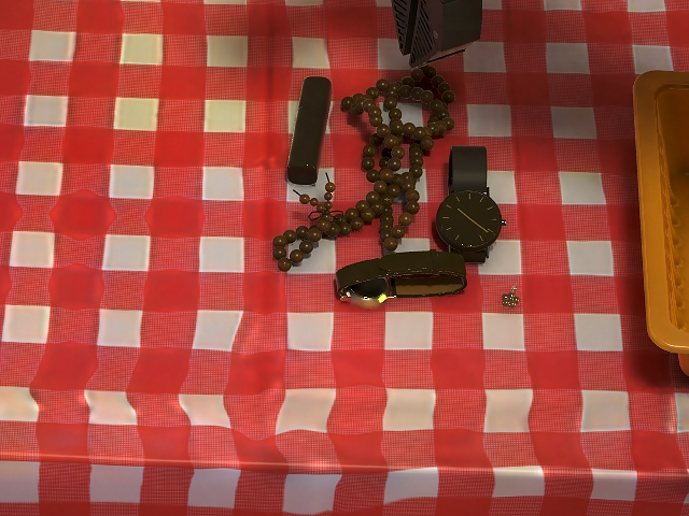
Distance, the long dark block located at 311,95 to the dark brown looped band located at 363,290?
Approx. 0.5 feet
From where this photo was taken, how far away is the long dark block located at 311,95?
Approx. 5.1 feet
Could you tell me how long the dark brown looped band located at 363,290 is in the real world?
Approx. 0.2 feet
